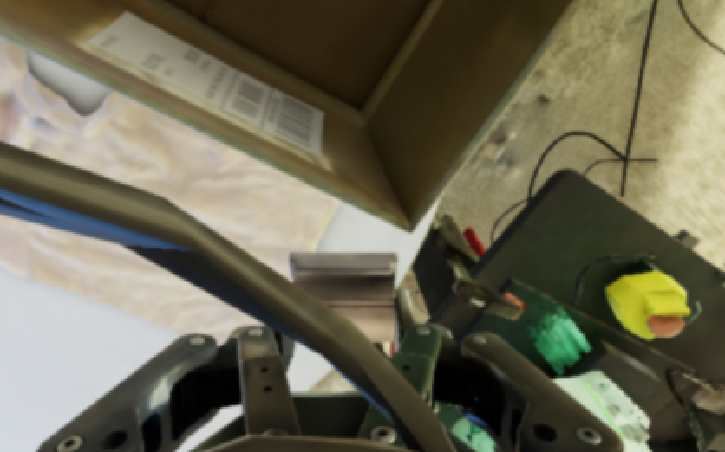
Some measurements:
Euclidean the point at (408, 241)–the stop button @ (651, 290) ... 11.9 in
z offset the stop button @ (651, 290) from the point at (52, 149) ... 4.3 in
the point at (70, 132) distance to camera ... 18.9 in
